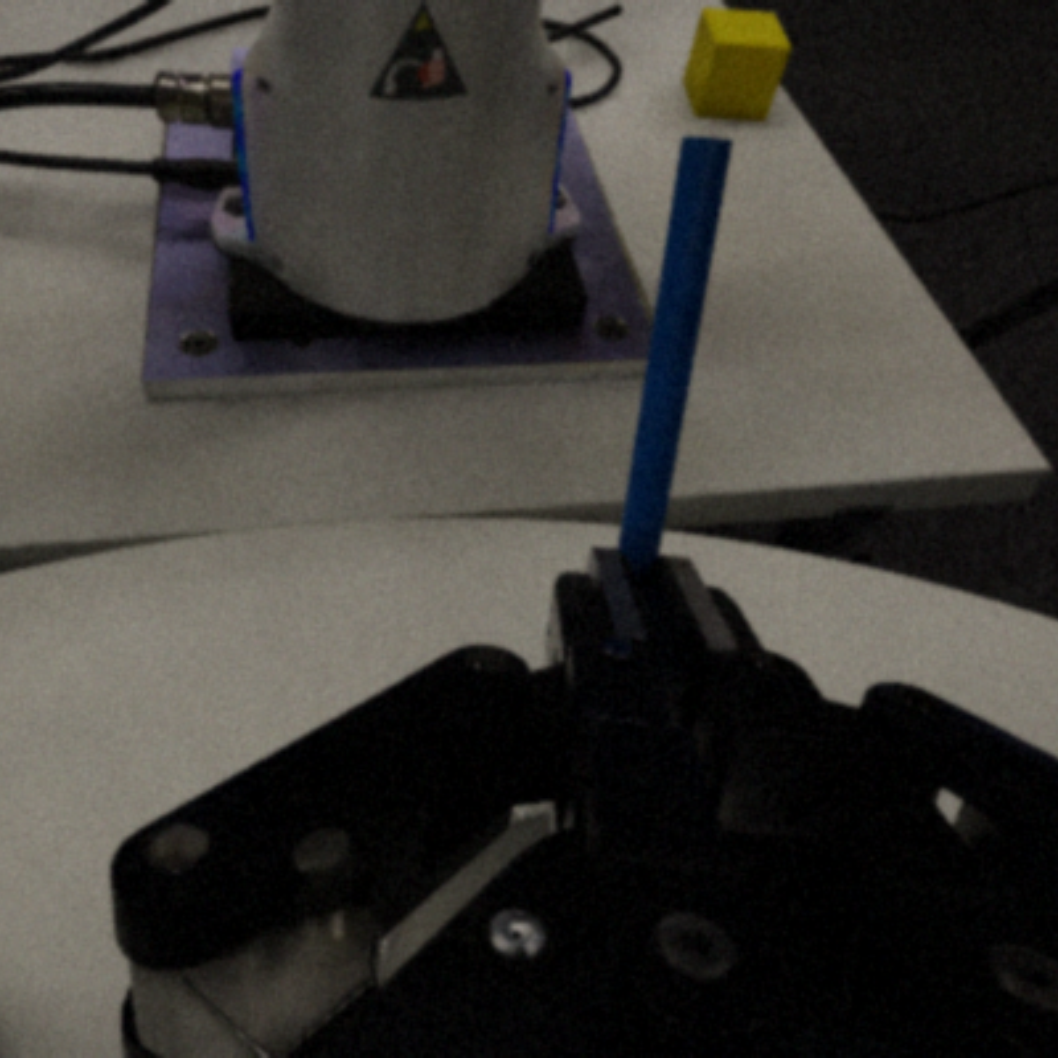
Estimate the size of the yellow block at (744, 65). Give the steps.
Real span ≈ 6.5 cm
Edge pixels: (688, 61), (783, 68)
Apparent span = √((783 − 688)² + (68 − 61)²) = 95 px
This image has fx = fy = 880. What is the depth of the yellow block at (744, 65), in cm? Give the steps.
Depth = focal length × real span ÷ apparent span = 880 × 6.5 ÷ 95 = 60.2 cm
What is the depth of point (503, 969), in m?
0.07
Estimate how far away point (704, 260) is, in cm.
13.9
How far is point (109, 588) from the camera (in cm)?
34.5
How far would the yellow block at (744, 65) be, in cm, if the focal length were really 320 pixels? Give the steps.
Depth = focal length × real span ÷ apparent span = 320 × 6.5 ÷ 95 = 21.9 cm
